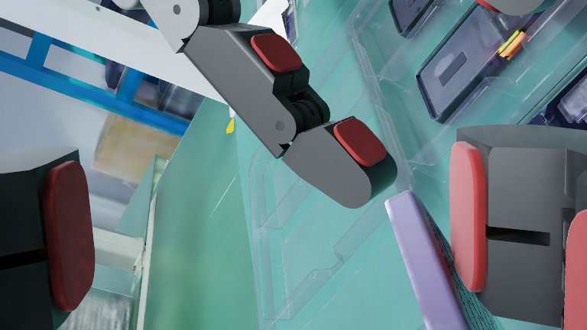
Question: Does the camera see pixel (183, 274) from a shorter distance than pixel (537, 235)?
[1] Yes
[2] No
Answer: 2

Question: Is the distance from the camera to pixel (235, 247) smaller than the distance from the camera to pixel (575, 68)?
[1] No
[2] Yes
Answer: 1

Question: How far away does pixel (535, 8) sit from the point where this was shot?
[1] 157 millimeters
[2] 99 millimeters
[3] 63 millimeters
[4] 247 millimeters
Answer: 4

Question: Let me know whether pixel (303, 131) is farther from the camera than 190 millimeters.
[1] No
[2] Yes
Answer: 2

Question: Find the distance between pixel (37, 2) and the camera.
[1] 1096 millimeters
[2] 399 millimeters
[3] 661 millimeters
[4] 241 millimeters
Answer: 3

